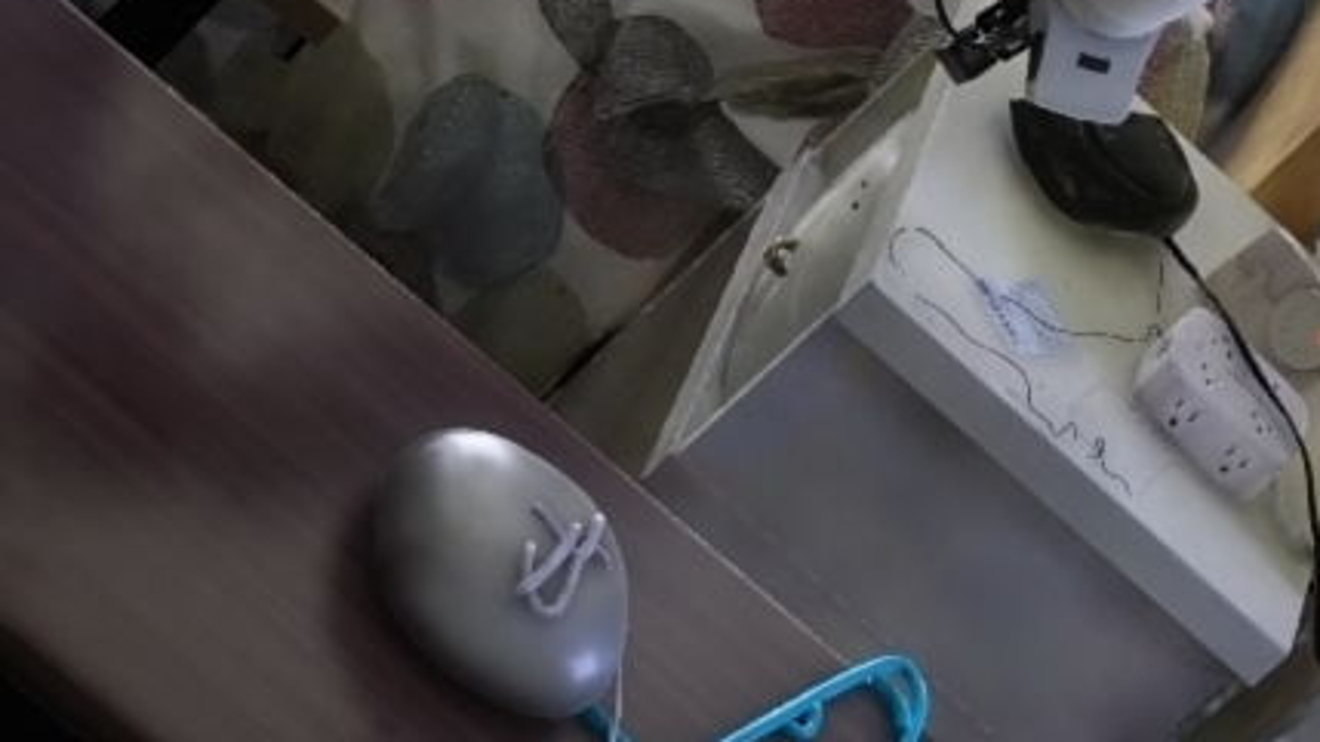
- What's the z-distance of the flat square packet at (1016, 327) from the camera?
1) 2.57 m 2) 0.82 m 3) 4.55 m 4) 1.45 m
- 3)
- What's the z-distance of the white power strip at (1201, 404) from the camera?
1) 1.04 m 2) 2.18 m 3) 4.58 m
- 3)
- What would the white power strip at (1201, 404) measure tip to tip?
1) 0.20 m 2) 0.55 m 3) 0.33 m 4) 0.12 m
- 4)
